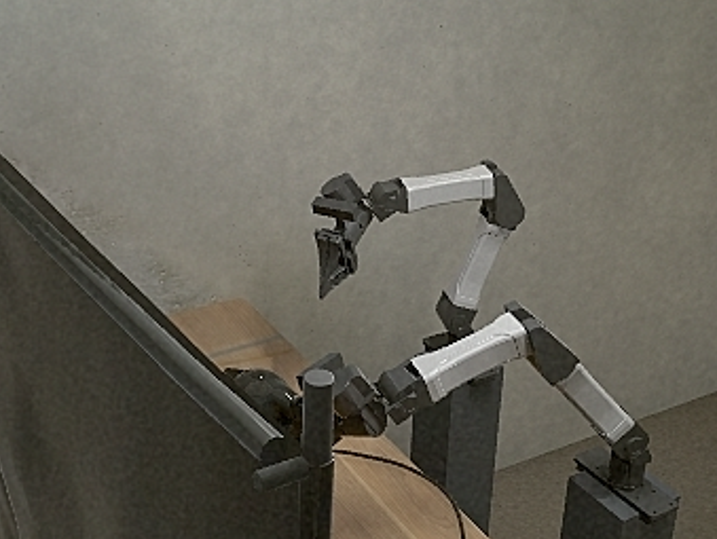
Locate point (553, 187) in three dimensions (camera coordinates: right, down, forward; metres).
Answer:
(0.555, -0.236, 2.879)

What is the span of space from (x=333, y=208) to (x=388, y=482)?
0.525 meters

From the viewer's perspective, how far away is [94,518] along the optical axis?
37.01 inches

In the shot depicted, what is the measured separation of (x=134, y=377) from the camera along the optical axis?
28.55 inches

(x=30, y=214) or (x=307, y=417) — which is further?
(x=30, y=214)

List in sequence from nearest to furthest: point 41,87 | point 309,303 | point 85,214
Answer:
point 41,87 → point 85,214 → point 309,303

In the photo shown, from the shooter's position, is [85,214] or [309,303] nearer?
[85,214]

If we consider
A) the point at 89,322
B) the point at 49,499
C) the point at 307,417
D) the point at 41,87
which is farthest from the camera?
the point at 41,87

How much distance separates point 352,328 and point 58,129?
994 mm

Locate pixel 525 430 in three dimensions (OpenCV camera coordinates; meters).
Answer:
(0.538, 0.519, 3.259)

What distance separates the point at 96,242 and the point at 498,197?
89.7 cm

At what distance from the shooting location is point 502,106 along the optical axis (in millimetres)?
2664

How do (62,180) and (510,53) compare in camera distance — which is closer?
(62,180)

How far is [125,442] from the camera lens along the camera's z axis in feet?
2.555

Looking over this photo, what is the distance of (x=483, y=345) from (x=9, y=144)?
109.0 cm

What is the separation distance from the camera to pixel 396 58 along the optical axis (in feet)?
7.981

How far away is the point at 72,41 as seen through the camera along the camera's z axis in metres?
2.016

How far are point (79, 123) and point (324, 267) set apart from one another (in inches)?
24.61

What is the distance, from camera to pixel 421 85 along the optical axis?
2504mm

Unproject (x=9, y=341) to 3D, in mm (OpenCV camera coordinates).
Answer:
(-368, 76, 1039)

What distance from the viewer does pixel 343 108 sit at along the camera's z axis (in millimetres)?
2414

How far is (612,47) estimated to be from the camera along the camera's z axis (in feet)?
9.114

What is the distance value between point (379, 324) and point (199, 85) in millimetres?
889
